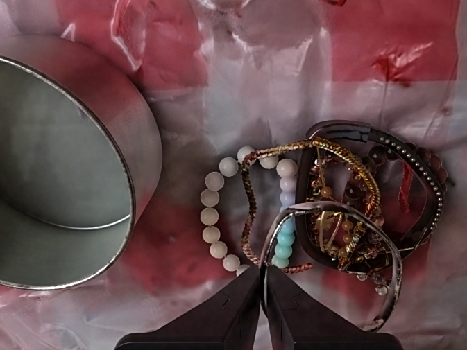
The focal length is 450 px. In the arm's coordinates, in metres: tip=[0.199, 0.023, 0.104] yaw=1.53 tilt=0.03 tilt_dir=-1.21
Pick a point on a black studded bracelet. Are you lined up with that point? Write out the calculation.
Black studded bracelet: pixel (434, 199)
Where the gripper would land: (269, 208)
Offset right in the picture ≈ 0.077 m
Offset up in the picture ≈ 0.016 m
Picture right, in the arm's axes = (cos(yaw), sin(yaw)) = (cos(1.53), sin(1.53)) = (0.041, 0.999)
Picture up, in the arm's axes = (-sin(yaw), cos(yaw)) = (-0.999, 0.041)
Move = offset right × picture right + offset up × picture up = 0.077 × (0.041, 0.999) + 0.016 × (-0.999, 0.041) = (-0.013, 0.078) m
Goal = tip + move = (0.199, 0.023) + (-0.013, 0.078) = (0.186, 0.101) m
Distance to move = √((-0.013)² + 0.078²) = 0.079 m
Lined up (within 0.02 m)? 0.079 ≥ 0.02, so no
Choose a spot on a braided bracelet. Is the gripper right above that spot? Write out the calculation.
Braided bracelet: pixel (335, 148)
Where the gripper would land: (269, 208)
Offset right in the picture ≈ 0.030 m
Offset up in the picture ≈ 0.038 m
Picture right, in the arm's axes = (cos(yaw), sin(yaw)) = (cos(1.53), sin(1.53)) = (0.041, 0.999)
Picture up, in the arm's axes = (-sin(yaw), cos(yaw)) = (-0.999, 0.041)
Move = offset right × picture right + offset up × picture up = 0.030 × (0.041, 0.999) + 0.038 × (-0.999, 0.041) = (-0.037, 0.032) m
Goal = tip + move = (0.199, 0.023) + (-0.037, 0.032) = (0.162, 0.055) m
Distance to move = √((-0.037)² + 0.032²) = 0.049 m
Lined up (within 0.02 m)? 0.049 ≥ 0.02, so no
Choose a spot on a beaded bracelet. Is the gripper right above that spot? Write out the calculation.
Beaded bracelet: pixel (214, 181)
Where the gripper would land: (269, 208)
Offset right in the picture ≈ -0.026 m
Offset up in the picture ≈ 0.020 m
Picture right, in the arm's axes = (cos(yaw), sin(yaw)) = (cos(1.53), sin(1.53)) = (0.041, 0.999)
Picture up, in the arm's axes = (-sin(yaw), cos(yaw)) = (-0.999, 0.041)
Move = offset right × picture right + offset up × picture up = -0.026 × (0.041, 0.999) + 0.020 × (-0.999, 0.041) = (-0.021, -0.025) m
Goal = tip + move = (0.199, 0.023) + (-0.021, -0.025) = (0.178, -0.002) m
Distance to move = √((-0.021)² + (-0.025)²) = 0.033 m
Lined up (within 0.02 m)? 0.033 ≥ 0.02, so no
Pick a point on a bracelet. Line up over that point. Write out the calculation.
Bracelet: pixel (380, 289)
Where the gripper would land: (269, 208)
Offset right in the picture ≈ 0.061 m
Offset up in the picture ≈ -0.041 m
Picture right, in the arm's axes = (cos(yaw), sin(yaw)) = (cos(1.53), sin(1.53)) = (0.041, 0.999)
Picture up, in the arm's axes = (-sin(yaw), cos(yaw)) = (-0.999, 0.041)
Move = offset right × picture right + offset up × picture up = 0.061 × (0.041, 0.999) + (-0.041) × (-0.999, 0.041) = (0.043, 0.059) m
Goal = tip + move = (0.199, 0.023) + (0.043, 0.059) = (0.242, 0.082) m
Distance to move = √(0.043² + 0.059²) = 0.073 m
Lined up already (within 0.02 m)? 0.073 ≥ 0.02, so no
